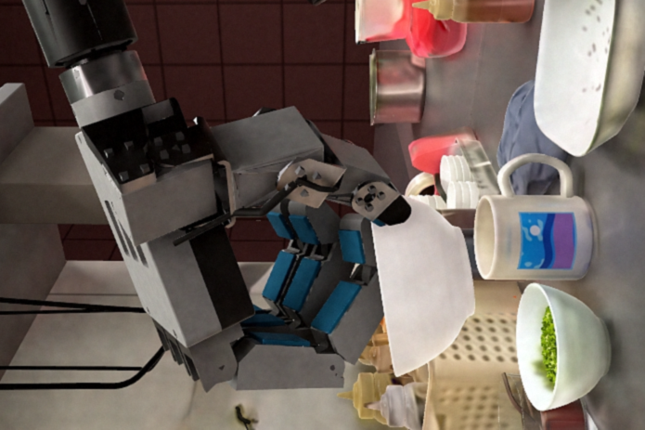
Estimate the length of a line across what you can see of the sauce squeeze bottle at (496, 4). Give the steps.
Physical size ~ 9.2 cm
Opposite edges: (453, 4), (534, 4)
Size in the image = 534 - 453 = 81 px
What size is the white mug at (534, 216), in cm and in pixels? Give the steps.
Physical size ~ 11.7 cm
Opposite edges: (534, 153), (534, 279)
Size in the image = 279 - 153 = 126 px
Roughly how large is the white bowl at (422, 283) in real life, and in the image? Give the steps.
Physical size ~ 8.5 cm
Opposite edges: (413, 198), (437, 355)
Size in the image = sqrt((437 - 413)**2 + (355 - 198)**2) = 159 px
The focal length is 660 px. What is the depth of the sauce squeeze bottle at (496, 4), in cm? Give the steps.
Distance from the camera = focal length * physical size / size in the image = 660 * 9.2 / 81 = 75.0 cm
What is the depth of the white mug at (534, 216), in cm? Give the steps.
Distance from the camera = focal length * physical size / size in the image = 660 * 11.7 / 126 = 61.3 cm
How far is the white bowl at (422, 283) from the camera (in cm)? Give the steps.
Distance from the camera = focal length * physical size / size in the image = 660 * 8.5 / 159 = 35.3 cm
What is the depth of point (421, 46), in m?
1.235
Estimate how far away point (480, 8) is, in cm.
75.3
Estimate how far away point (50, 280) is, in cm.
109.1
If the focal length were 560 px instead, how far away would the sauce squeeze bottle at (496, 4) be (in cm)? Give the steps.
Distance from the camera = focal length * physical size / size in the image = 560 * 9.2 / 81 = 63.6 cm
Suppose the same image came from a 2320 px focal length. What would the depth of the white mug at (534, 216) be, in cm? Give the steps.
Distance from the camera = focal length * physical size / size in the image = 2320 * 11.7 / 126 = 215.4 cm
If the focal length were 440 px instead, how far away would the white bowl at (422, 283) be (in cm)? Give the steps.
Distance from the camera = focal length * physical size / size in the image = 440 * 8.5 / 159 = 23.5 cm
